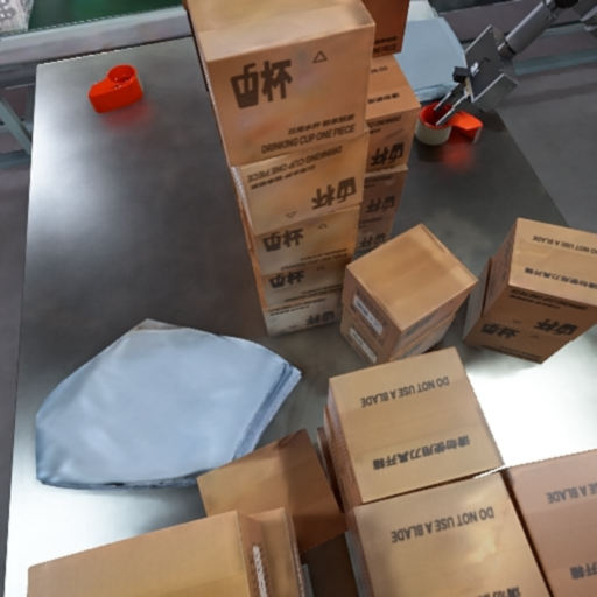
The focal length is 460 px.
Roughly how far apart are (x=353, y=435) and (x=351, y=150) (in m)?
0.309

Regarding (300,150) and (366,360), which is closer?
(300,150)

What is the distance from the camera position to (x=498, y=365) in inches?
34.01

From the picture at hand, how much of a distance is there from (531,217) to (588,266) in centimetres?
37.3

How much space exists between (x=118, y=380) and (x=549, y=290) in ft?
2.432

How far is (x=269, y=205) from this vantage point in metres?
0.543

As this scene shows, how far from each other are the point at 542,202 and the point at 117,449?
3.333 ft

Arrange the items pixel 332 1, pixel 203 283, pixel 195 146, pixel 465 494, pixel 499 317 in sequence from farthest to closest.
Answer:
pixel 195 146 > pixel 203 283 > pixel 499 317 > pixel 465 494 > pixel 332 1

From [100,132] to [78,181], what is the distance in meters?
0.169

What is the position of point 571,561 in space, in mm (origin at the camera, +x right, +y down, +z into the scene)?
(245, 235, 409)

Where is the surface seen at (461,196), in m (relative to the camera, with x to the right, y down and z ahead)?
(0.375, -0.235, 1.052)

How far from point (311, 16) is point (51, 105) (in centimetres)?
115.5

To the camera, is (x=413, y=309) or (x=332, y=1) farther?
(x=413, y=309)

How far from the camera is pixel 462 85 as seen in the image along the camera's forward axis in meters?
1.010

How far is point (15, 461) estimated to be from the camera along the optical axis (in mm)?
825

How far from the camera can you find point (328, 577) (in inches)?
28.30

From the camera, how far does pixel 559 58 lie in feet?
6.122

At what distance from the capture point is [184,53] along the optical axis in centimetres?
134.3

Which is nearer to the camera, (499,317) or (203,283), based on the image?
(499,317)

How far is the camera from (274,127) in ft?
1.465

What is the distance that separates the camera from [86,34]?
1.354 meters

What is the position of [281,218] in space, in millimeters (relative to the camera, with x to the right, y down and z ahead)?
(-21, -100, 573)

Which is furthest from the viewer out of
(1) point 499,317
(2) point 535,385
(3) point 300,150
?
(2) point 535,385
